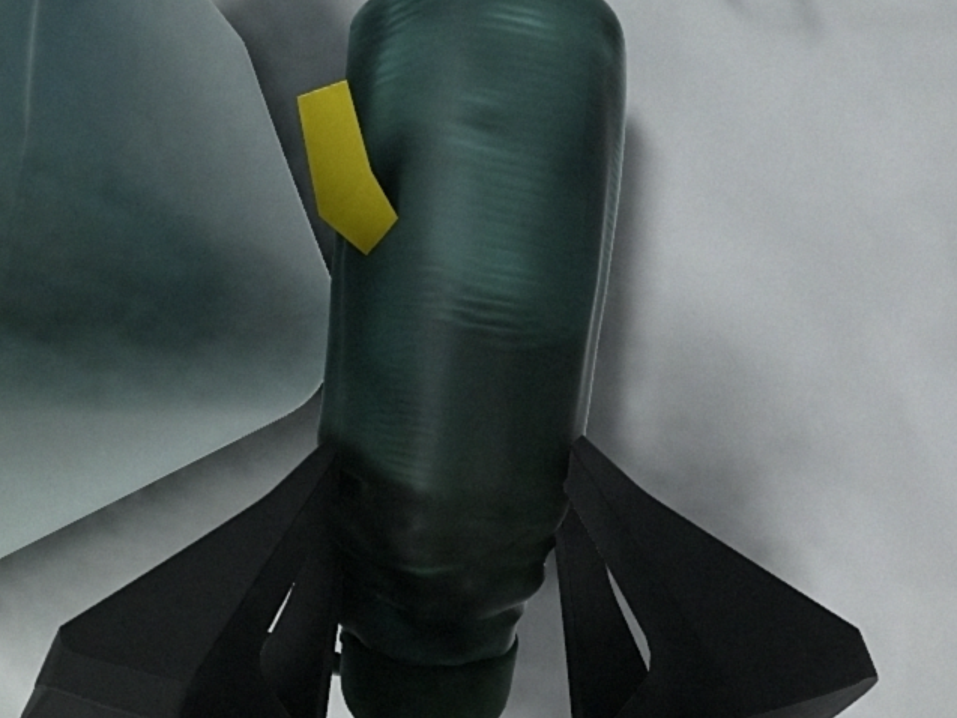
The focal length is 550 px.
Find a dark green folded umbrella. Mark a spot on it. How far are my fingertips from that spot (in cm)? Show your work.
Where the fingertips would meet: pixel (452, 450), depth ≈ 11.6 cm
Dark green folded umbrella: pixel (514, 206), depth ≈ 9.0 cm
Ahead = object depth - fingertip depth = 9.0 - 11.6 = -2.6 cm
Right of the fingertips ≈ 1.0 cm
Down from the fingertips ≈ -4.6 cm
Straight-line distance = √(ahead² + right² + down²) = √((-2.6)² + 1.0² + (-4.6)²) = 5.4 cm
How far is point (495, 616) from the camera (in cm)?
9.7
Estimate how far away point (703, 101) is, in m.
0.155
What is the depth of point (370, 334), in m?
0.096
